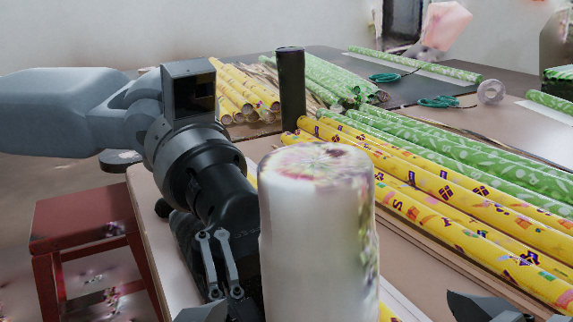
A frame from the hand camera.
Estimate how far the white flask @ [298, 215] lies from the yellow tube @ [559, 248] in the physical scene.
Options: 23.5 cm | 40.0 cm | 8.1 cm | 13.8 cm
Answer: 40.0 cm
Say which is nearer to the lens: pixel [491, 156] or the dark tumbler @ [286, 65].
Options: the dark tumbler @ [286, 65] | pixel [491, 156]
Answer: pixel [491, 156]
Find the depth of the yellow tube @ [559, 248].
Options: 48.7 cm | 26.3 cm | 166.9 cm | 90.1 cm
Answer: 48.7 cm
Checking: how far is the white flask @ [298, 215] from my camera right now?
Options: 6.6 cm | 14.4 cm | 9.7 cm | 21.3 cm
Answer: 21.3 cm
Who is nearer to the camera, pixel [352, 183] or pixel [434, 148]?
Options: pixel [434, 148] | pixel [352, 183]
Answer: pixel [352, 183]
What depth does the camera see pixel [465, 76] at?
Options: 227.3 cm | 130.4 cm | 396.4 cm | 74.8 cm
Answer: 130.4 cm
